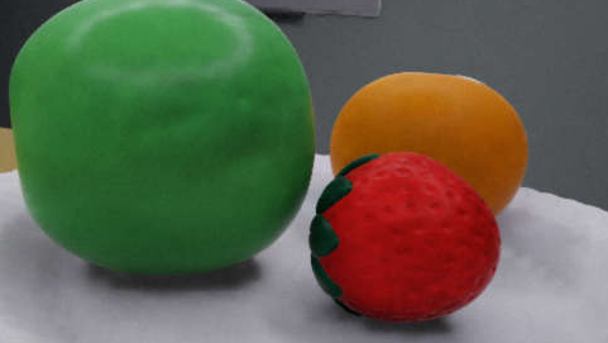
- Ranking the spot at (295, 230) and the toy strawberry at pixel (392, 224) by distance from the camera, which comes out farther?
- The spot at (295, 230).
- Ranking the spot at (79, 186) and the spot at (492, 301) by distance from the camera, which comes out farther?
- The spot at (492, 301).
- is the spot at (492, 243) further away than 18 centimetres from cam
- No.
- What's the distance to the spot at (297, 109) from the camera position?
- 12.3 centimetres.
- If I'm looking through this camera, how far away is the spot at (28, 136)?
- 11.0 centimetres.
